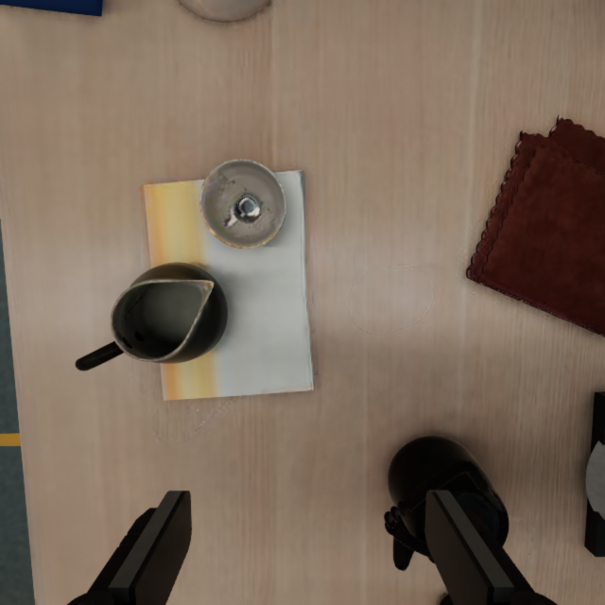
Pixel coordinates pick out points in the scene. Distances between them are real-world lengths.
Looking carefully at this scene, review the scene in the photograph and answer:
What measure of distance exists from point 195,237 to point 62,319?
0.511 feet

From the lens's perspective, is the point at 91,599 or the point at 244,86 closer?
the point at 91,599

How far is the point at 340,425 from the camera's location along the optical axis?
32.2 cm

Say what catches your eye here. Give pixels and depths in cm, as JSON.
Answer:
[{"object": "black teapot", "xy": [433, 469], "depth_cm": 27.4}, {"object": "black pitcher", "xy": [166, 311], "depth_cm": 30.0}, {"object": "small grey bowl", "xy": [257, 214], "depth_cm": 28.8}]

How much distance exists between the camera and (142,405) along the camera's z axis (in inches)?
12.53

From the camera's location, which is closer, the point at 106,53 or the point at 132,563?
the point at 132,563

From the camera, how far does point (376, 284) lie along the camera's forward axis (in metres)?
0.308

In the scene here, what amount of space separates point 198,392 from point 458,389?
26.2 cm

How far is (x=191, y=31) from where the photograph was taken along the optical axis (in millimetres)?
284

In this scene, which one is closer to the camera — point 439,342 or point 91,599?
point 91,599

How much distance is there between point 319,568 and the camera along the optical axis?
13.29 inches

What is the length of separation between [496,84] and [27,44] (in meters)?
0.429

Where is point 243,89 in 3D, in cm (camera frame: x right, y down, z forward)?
(-5.4, -19.6, 28.9)

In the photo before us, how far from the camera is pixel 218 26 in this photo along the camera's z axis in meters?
0.284

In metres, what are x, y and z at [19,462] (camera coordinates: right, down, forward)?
(-1.162, 0.658, 1.289)

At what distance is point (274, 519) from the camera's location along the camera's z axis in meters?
0.332

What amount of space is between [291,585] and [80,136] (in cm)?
50.2

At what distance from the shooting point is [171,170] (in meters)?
0.296
